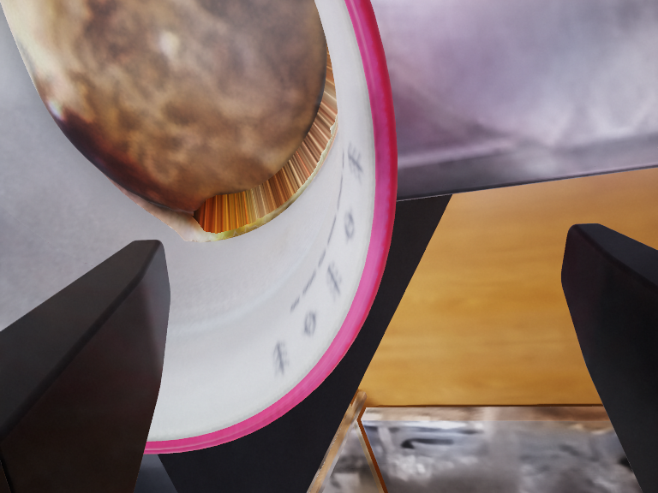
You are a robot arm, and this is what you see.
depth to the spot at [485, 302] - 49.4 inches
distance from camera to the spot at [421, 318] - 51.9 inches
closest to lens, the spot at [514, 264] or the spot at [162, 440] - the spot at [162, 440]
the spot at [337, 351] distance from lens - 6.2 inches
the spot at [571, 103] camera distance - 8.4 inches
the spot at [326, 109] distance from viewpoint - 8.2 inches
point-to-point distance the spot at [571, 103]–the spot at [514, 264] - 39.9 inches
